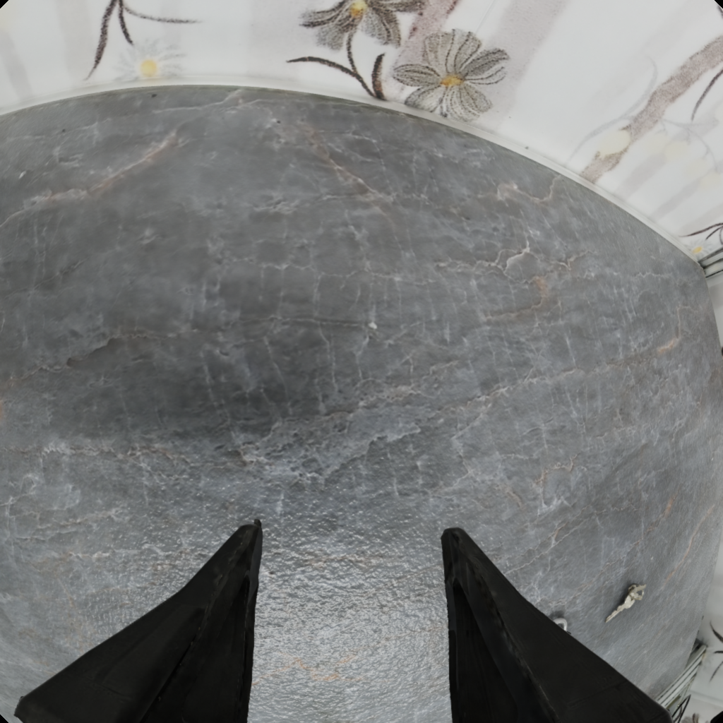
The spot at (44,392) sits 13.9 centimetres from the camera.
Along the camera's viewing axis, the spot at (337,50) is 21.7 centimetres out.
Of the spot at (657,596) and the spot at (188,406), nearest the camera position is the spot at (188,406).
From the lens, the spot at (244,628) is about 7.0 centimetres away.
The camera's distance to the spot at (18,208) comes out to 14.7 centimetres.
